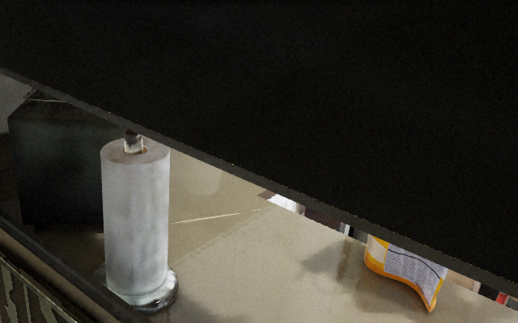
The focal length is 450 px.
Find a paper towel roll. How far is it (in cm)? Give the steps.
Position in the image: (125, 257)
Edge pixels: (103, 216), (168, 216)
Apparent size = 168 - 103 = 65 px
Actual size ≈ 11.8 cm
Distance from the camera = focal length * actual size / apparent size = 450 * 11.8 / 65 = 81.7 cm
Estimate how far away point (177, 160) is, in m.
1.53
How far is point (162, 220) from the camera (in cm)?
84.7
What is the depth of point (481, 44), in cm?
30.5
